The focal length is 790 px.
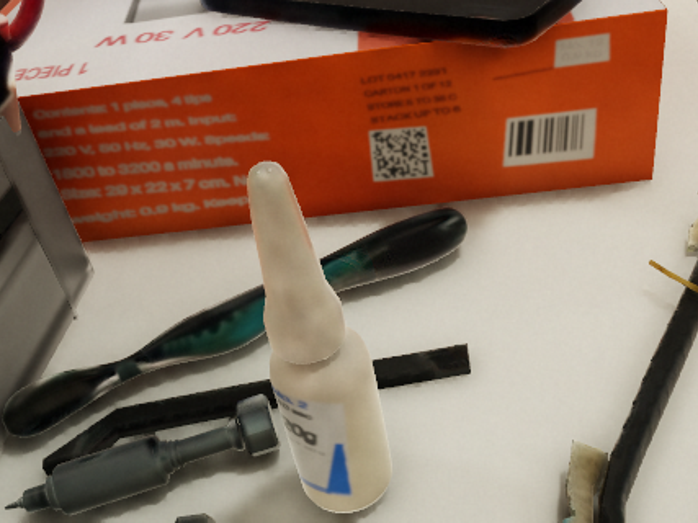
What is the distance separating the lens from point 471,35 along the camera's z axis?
284mm

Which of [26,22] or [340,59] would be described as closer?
[26,22]

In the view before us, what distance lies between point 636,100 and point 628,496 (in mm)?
161

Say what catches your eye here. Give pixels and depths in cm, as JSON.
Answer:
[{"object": "white glue bottle", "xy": [322, 442], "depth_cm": 20.5}, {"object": "grey screwdriver", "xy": [82, 474], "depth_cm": 23.3}, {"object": "long black strip", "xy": [682, 334], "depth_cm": 25.2}]

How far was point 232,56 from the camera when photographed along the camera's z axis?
1.036 ft

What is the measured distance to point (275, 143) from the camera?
0.326 metres

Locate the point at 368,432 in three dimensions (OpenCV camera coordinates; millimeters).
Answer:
(5, 45, 209)

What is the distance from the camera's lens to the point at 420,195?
339 mm

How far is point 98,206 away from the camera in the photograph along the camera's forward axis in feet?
1.143

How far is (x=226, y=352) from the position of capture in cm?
28.3

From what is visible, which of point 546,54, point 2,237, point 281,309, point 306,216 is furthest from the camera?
point 306,216

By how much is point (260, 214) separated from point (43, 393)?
0.438 ft

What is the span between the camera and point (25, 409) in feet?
0.849

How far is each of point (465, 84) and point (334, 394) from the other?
0.520 ft

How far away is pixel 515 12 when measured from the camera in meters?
0.303

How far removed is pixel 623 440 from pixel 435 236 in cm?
10.6

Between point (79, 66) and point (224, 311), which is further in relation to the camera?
point (79, 66)

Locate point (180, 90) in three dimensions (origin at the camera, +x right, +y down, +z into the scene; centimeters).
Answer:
(-6.7, -6.8, 31.3)
